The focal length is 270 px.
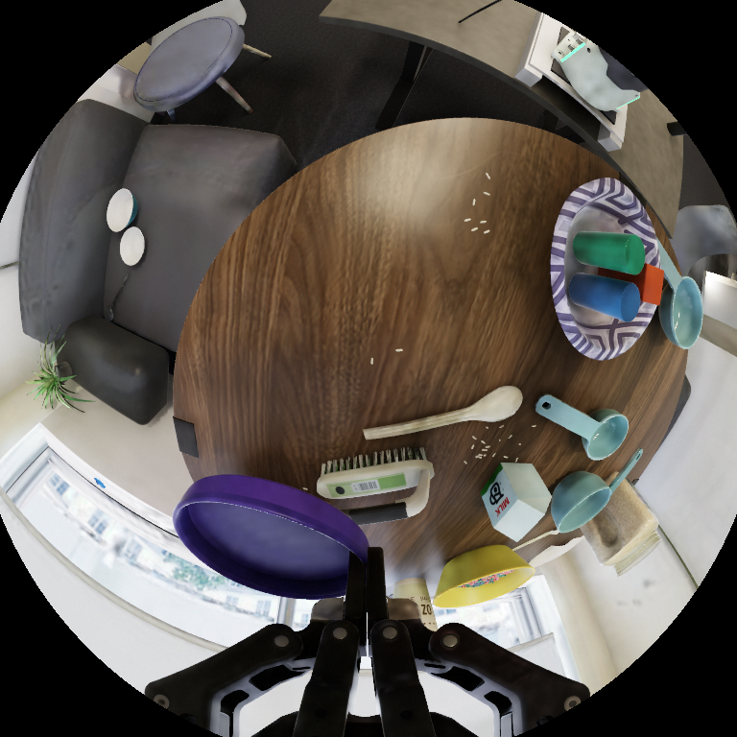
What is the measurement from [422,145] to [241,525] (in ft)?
0.821

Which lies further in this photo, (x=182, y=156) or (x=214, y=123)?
(x=214, y=123)

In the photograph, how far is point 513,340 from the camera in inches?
8.06

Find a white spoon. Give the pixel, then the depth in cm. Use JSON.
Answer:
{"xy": [492, 403], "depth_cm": 22.0}

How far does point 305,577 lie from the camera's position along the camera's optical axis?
0.121 metres

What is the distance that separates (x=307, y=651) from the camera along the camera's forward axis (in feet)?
0.167

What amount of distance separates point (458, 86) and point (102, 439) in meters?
2.254

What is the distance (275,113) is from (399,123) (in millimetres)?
590

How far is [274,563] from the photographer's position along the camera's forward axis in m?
0.116

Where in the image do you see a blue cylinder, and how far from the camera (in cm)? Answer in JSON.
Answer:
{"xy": [623, 301], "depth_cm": 12.5}

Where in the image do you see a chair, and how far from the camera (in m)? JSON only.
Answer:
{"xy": [233, 94], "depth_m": 0.655}

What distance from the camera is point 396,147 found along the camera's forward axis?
14.4cm

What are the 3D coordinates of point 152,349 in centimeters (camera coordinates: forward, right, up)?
(81.8, -83.1, 7.2)

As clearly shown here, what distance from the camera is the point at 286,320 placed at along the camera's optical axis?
19.6cm

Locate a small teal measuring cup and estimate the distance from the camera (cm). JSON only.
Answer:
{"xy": [607, 427], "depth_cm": 23.7}

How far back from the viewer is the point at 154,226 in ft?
2.366

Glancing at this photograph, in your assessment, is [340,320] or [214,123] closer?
[340,320]

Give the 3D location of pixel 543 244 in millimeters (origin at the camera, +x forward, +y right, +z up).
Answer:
(170, 139, 99)

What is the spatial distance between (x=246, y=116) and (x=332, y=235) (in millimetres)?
1431

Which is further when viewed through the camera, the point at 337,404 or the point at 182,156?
the point at 182,156

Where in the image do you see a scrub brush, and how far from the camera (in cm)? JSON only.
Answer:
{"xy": [412, 476], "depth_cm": 22.4}

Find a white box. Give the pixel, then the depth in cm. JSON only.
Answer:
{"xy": [528, 500], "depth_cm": 21.2}

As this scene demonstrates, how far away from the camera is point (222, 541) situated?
0.110m
